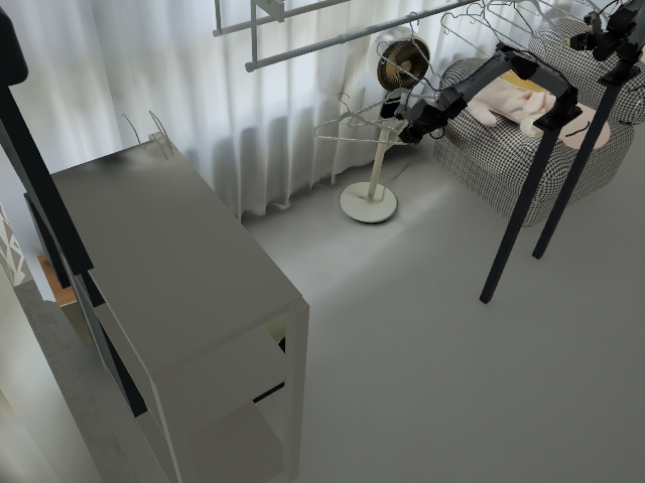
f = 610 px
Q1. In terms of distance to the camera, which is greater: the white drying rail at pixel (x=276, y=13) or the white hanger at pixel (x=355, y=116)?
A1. The white hanger

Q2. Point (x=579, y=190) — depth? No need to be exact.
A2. 332cm

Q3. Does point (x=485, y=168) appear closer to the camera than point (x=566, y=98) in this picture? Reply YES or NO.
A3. NO

